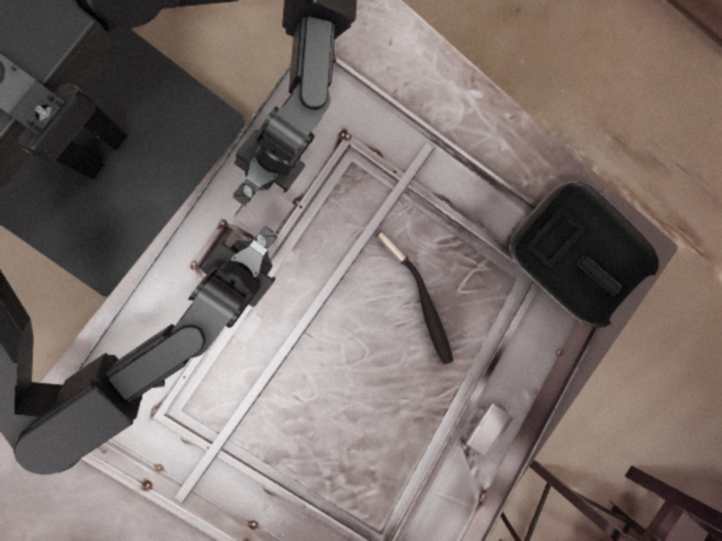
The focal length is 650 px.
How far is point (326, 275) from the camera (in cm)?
130.3
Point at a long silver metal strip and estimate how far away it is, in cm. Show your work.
Location: (229, 427)
Endpoints: (178, 500), (430, 145)
Span in pixels = √((430 − 178)² + (500 − 145)²) = 435 px
Real span ≈ 85.6 cm
Depth = focal length × real span / span in pixels = 650 × 85.6 / 435 = 127.9 cm
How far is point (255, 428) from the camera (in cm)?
128.4
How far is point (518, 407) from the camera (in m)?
1.369
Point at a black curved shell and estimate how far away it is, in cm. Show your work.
Location: (579, 219)
Endpoints: (547, 292), (620, 214)
Span in pixels = √((620 − 547)² + (292 − 214)²) = 107 px
Real span ≈ 21.3 cm
Depth = focal length × real span / span in pixels = 650 × 21.3 / 107 = 129.4 cm
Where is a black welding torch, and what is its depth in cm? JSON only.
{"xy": [438, 336], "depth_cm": 130.8}
